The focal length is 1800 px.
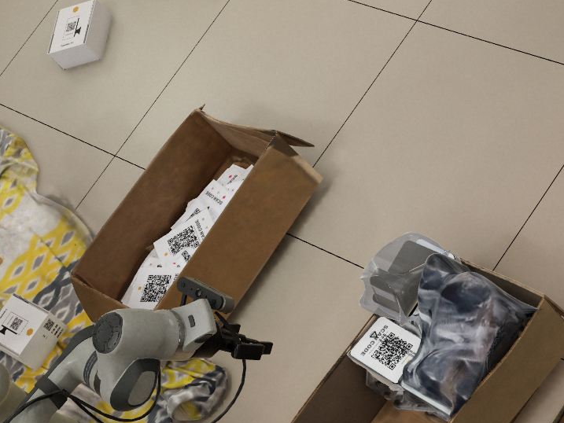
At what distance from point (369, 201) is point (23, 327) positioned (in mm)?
864

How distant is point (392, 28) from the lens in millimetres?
4113

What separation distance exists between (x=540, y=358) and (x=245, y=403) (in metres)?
0.712

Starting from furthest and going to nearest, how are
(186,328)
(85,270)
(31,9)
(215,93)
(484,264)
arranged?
1. (31,9)
2. (215,93)
3. (85,270)
4. (484,264)
5. (186,328)

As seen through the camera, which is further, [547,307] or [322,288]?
[322,288]

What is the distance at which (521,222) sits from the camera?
11.850ft

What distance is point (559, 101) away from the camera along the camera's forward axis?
373.1cm

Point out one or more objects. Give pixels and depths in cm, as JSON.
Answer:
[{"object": "white product box", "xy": [30, 325], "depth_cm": 410.0}]

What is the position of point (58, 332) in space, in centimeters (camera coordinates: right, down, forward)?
(-51.1, 27.8, 412.5)

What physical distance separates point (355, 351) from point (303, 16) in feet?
3.738

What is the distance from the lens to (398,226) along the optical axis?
12.399ft

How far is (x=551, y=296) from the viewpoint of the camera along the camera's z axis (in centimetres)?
347.6

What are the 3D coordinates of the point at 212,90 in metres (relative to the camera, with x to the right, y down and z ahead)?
(-0.166, -0.290, 4.328)

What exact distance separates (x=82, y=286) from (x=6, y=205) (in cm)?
65.7

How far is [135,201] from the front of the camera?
4028mm

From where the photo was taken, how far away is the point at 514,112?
3779 mm

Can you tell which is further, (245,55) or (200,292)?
(245,55)

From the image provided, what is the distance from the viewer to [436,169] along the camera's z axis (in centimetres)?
381.0
